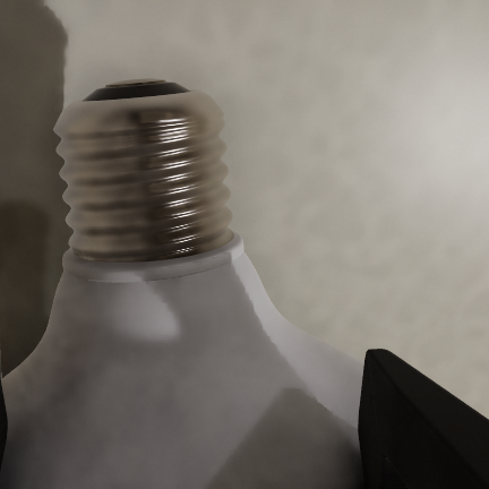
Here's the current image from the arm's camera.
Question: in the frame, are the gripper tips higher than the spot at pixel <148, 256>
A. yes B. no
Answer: B

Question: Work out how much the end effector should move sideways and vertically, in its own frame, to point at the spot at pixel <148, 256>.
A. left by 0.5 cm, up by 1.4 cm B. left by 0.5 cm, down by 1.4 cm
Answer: A

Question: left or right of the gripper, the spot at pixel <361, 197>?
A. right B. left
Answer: A

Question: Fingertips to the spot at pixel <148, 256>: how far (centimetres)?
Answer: 1.9 cm

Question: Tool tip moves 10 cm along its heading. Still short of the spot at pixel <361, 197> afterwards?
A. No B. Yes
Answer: A

